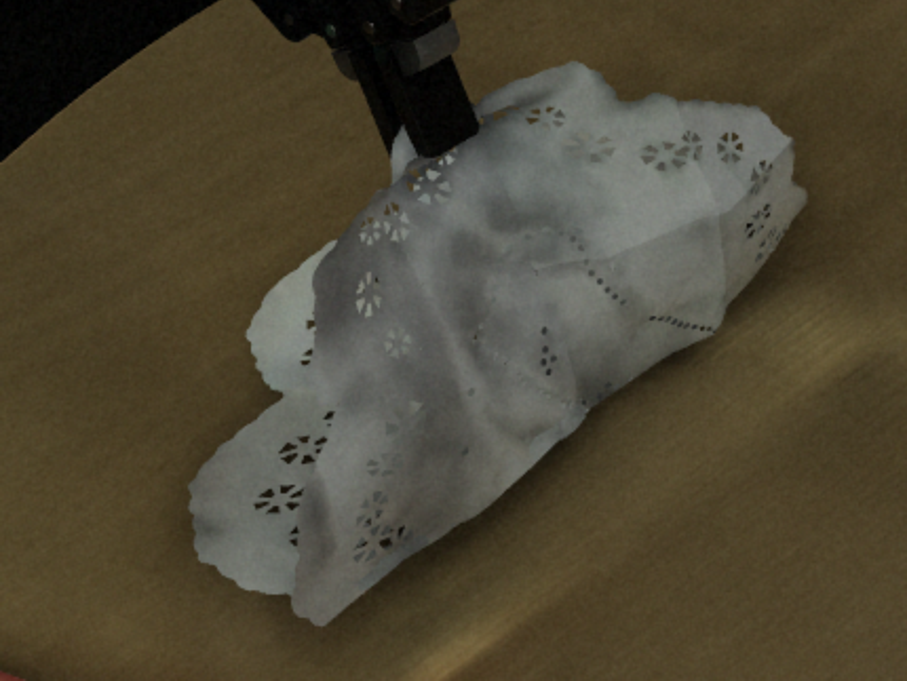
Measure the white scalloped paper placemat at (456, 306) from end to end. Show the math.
True size: about 20.7 cm
Edge pixels: (190, 512), (722, 103)
Apparent size = sqrt((722 - 190)^2 + (512 - 103)^2) = 671 px
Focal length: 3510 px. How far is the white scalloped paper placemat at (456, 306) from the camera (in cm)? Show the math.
Distance = focal length * true size / apparent size = 3510 * 20.7 / 671 = 108.3 cm
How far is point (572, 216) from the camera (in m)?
1.087
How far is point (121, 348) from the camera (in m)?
1.133
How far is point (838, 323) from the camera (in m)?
1.143
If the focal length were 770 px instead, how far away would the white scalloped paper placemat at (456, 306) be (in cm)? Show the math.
Distance = focal length * true size / apparent size = 770 * 20.7 / 671 = 23.8 cm
